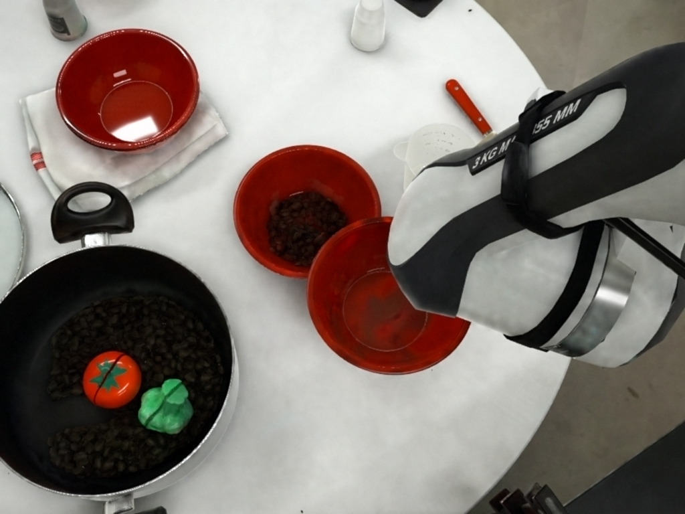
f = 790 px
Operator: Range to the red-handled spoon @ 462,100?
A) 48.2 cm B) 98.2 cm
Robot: B)
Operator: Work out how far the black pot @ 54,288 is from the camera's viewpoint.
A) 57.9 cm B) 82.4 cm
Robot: B)
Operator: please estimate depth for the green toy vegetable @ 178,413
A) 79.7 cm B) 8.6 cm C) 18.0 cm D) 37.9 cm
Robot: A)
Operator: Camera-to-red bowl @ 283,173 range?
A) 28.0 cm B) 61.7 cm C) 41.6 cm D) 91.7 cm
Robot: D)
